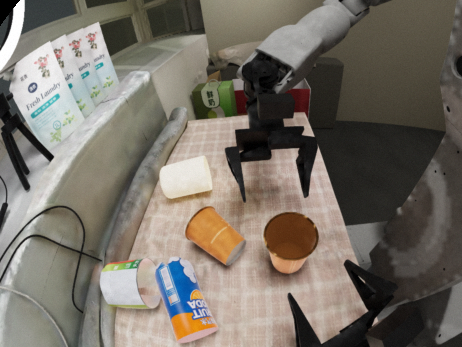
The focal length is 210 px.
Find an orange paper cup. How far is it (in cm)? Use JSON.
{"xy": [223, 244], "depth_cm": 31.4}
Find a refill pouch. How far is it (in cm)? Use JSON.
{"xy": [53, 101], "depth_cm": 27.4}
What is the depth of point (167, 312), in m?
0.252
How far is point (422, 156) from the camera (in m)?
1.279
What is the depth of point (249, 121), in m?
0.325
